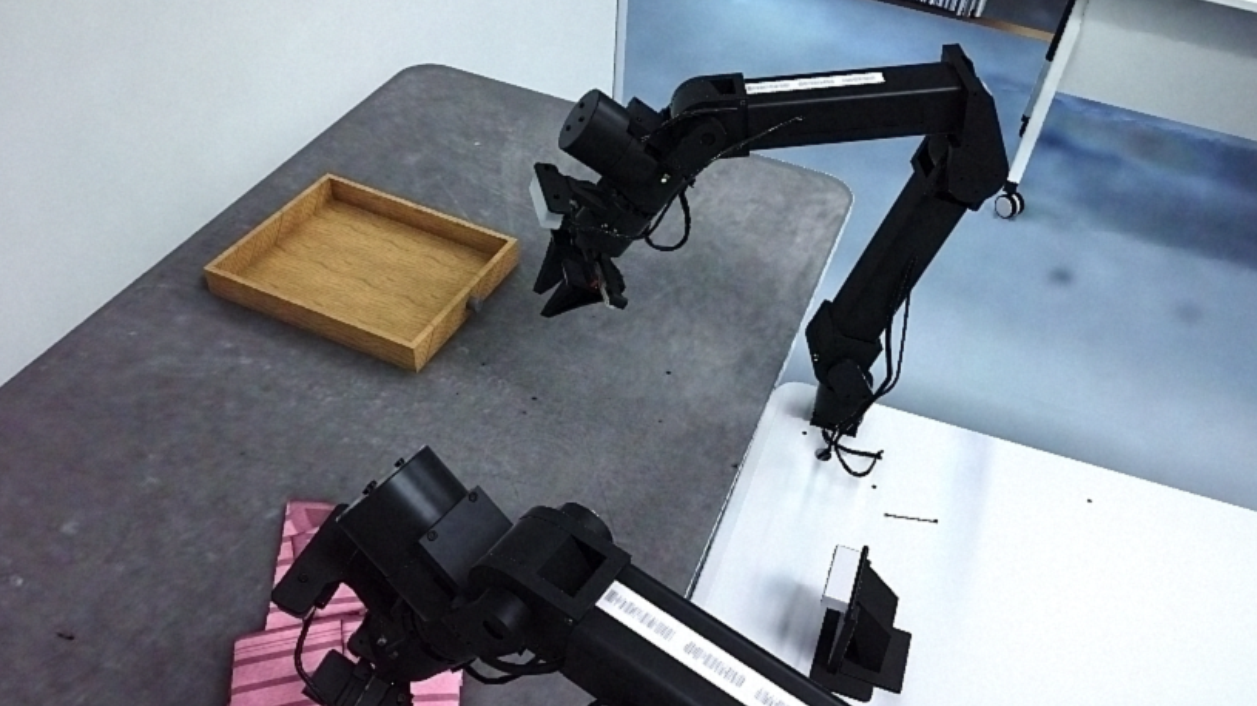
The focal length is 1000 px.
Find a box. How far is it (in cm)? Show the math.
Pixel: (429, 285)
Endpoints: (259, 225), (479, 311)
Size in the image = √((479 − 259)² + (311 − 225)²) = 236 px
True size ≈ 30.7 cm
Distance from the camera = focal length × true size / size in the image = 1000 × 30.7 / 236 = 130.1 cm
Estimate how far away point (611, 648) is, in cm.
46.3
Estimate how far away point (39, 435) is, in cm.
103.4
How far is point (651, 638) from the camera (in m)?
0.47
